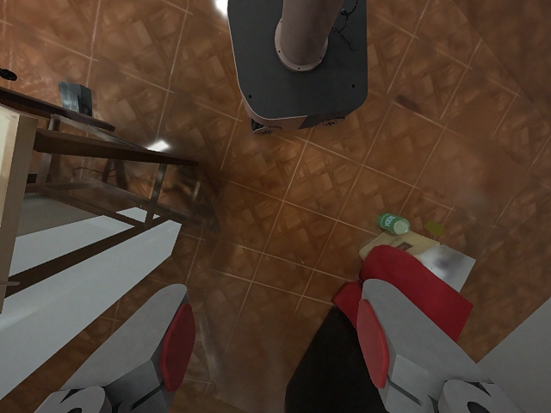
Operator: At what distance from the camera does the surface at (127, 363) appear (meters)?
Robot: 0.063 meters
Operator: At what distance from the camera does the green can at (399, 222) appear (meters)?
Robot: 0.878 meters
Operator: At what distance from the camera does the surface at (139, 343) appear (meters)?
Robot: 0.070 meters
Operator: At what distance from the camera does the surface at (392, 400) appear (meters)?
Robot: 0.069 meters
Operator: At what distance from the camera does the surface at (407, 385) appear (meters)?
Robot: 0.063 meters
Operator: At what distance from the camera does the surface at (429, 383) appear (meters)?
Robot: 0.058 meters
